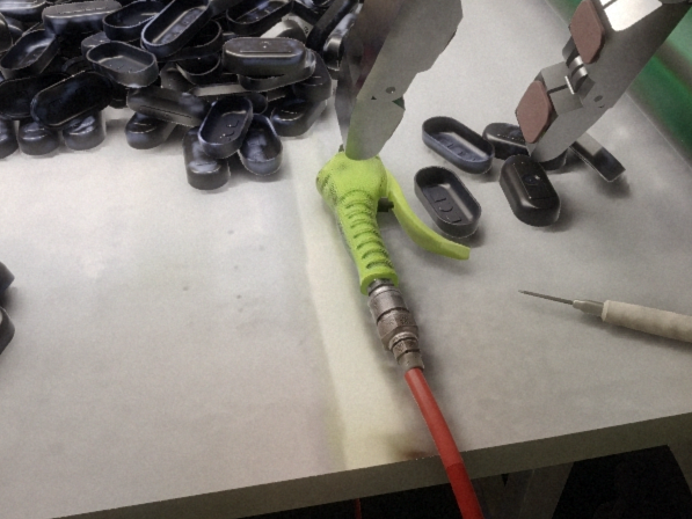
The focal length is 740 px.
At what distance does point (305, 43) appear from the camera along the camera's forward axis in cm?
53.7

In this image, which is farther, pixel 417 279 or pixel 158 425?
pixel 417 279

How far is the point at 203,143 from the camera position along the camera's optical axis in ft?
1.54

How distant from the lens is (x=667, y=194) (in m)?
0.47

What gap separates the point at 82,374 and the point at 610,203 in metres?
0.32

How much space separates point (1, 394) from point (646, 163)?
40.8 cm

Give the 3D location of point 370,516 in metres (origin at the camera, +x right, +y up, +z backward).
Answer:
(0.036, -0.382, -1.107)

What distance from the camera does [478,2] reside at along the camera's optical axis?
2.138ft

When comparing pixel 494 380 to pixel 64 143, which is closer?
pixel 494 380

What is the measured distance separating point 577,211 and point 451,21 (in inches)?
7.09

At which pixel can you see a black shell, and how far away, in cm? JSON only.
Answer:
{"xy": [195, 162], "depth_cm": 47.4}

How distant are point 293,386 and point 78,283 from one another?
0.473ft

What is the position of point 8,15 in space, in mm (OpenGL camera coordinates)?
(-264, 191, -579)

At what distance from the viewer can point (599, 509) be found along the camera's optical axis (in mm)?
710

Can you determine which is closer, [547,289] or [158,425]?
[158,425]

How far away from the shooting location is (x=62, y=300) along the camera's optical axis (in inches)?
16.12

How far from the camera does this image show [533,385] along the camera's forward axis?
366 millimetres

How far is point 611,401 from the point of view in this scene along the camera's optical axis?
35.9cm

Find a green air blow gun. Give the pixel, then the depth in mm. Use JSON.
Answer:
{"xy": [358, 192], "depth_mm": 436}
